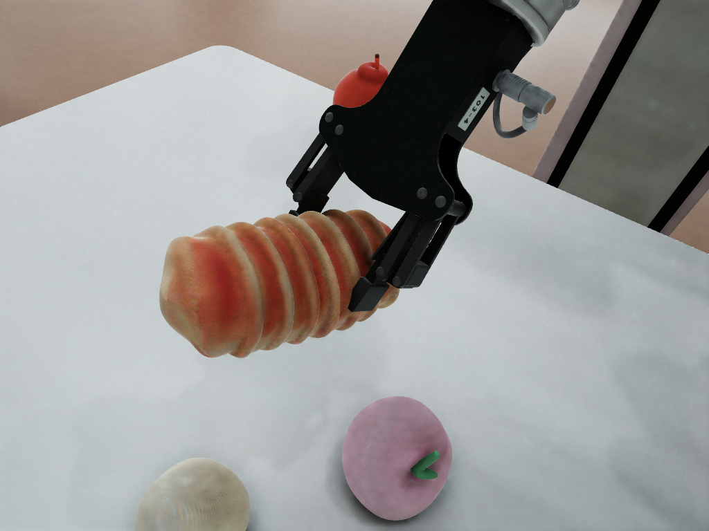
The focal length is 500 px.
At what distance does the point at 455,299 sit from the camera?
424mm

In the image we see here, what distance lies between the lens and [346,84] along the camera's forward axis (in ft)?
1.77

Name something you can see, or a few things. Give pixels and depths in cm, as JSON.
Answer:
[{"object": "pink toy peach", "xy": [392, 457], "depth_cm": 27.4}, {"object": "orange brown striped bread", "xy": [320, 254], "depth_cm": 23.9}]

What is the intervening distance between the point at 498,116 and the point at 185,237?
0.17 m

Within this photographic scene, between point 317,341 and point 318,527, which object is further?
point 317,341

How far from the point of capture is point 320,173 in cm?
26.7

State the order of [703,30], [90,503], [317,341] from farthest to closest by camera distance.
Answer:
1. [703,30]
2. [317,341]
3. [90,503]

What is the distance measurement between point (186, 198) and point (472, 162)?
0.32m

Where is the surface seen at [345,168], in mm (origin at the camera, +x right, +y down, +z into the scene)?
(-5, -49, 253)

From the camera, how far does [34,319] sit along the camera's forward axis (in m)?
0.35

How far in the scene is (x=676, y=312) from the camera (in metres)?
0.46

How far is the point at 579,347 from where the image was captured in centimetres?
40.8

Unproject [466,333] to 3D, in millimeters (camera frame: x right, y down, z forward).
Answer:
(89, 54, 399)

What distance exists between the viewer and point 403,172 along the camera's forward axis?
0.767 feet

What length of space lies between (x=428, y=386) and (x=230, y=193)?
0.26m

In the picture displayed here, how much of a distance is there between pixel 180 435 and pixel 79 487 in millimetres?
57

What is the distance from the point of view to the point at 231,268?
20.6 centimetres

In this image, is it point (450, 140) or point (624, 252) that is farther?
point (624, 252)
